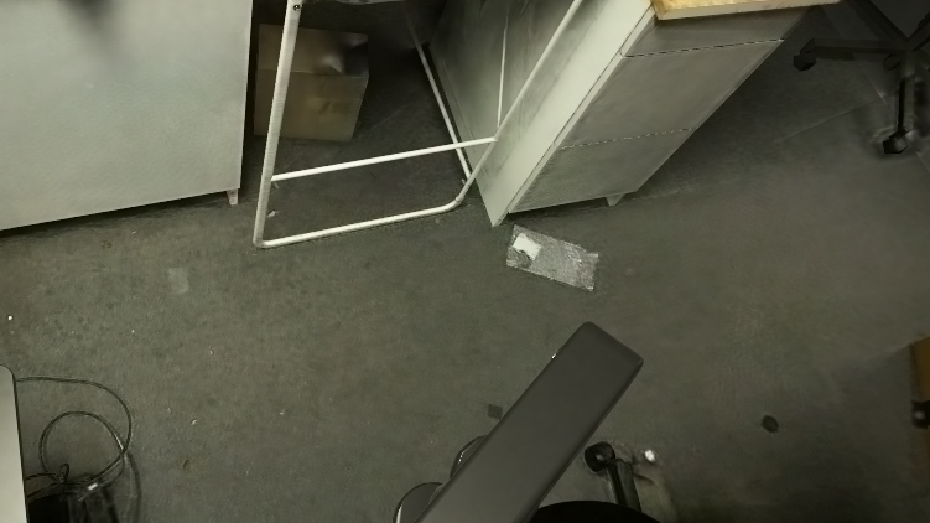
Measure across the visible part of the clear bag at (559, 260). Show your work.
Real size ~ 24.7 cm
Opposite edges: (508, 243), (595, 272)
Apparent size = sqrt((595 - 508)**2 + (272 - 243)**2) = 92 px
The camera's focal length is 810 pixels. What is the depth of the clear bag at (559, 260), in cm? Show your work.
Distance = focal length * real size / apparent size = 810 * 24.7 / 92 = 217.5 cm
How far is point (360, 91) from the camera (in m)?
1.949
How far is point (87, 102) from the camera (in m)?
1.439
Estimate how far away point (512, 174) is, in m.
1.987
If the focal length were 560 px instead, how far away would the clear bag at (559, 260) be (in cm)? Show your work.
Distance = focal length * real size / apparent size = 560 * 24.7 / 92 = 150.3 cm
